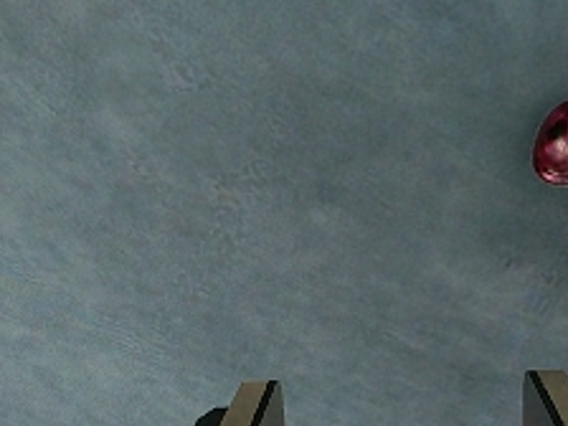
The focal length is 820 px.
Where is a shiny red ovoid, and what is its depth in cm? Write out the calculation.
Pixel: (559, 140)
Edges: (566, 98), (566, 184)
Apparent span = 184 − 98 = 86 px
True span ≈ 2.1 cm
Distance from the camera = focal length × true span ÷ apparent span = 820 × 2.1 ÷ 86 = 20.0 cm
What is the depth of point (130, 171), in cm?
26.2
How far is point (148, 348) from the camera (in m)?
0.314
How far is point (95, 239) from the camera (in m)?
0.285
